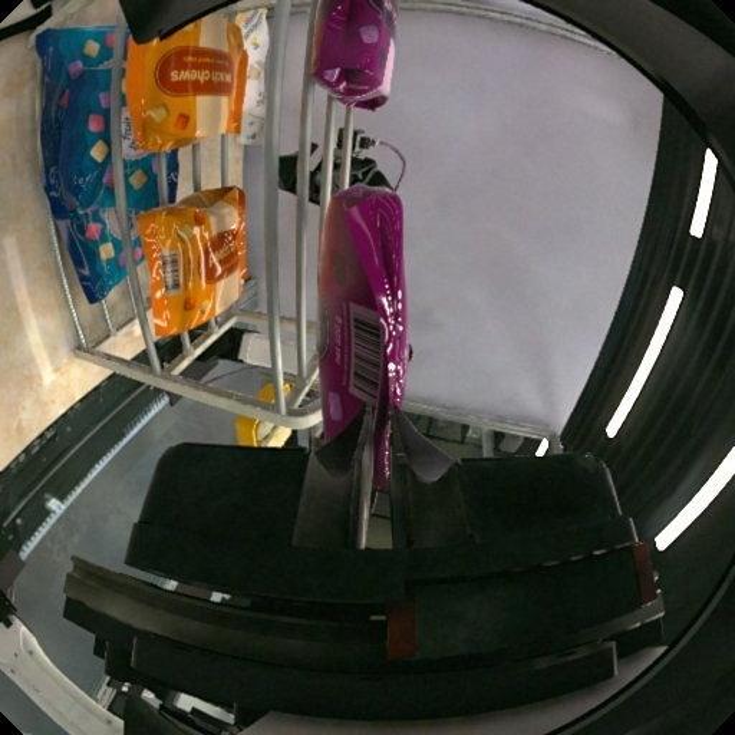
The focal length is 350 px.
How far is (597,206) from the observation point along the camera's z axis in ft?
1.95

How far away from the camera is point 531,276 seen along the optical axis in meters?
0.72

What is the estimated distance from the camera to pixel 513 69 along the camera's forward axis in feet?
1.62

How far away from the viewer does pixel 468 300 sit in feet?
2.60

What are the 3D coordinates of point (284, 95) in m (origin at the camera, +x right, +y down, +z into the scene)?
(-0.196, -0.645, 0.629)

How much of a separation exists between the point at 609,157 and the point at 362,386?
2.631 ft

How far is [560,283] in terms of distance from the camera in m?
0.71

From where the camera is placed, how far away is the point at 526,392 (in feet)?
2.87

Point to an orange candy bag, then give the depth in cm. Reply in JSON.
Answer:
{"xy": [183, 296], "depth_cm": 30.1}

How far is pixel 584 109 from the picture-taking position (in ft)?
1.62

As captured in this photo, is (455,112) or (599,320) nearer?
(455,112)

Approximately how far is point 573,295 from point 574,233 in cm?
14.9

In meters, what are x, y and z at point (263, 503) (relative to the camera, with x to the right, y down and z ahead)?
(-0.011, 0.014, 0.033)

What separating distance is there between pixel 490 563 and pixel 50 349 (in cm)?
54.2

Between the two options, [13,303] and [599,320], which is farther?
[599,320]

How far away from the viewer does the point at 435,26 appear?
0.48m

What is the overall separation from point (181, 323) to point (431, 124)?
2.121 ft

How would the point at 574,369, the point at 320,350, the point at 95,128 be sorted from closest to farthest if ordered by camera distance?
the point at 320,350, the point at 95,128, the point at 574,369
